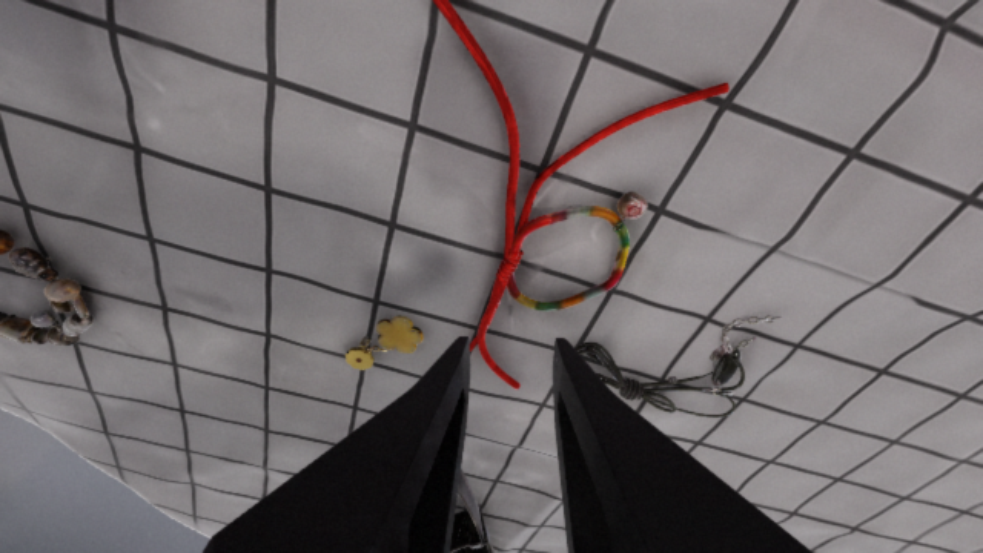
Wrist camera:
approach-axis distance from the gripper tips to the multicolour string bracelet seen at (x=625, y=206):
0.05 m.
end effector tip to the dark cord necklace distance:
0.09 m.
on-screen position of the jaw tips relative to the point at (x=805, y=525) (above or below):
Above.
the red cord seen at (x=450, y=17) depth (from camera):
0.11 m.
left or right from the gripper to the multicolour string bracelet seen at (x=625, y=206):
Right.
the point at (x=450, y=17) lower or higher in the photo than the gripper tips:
Higher.
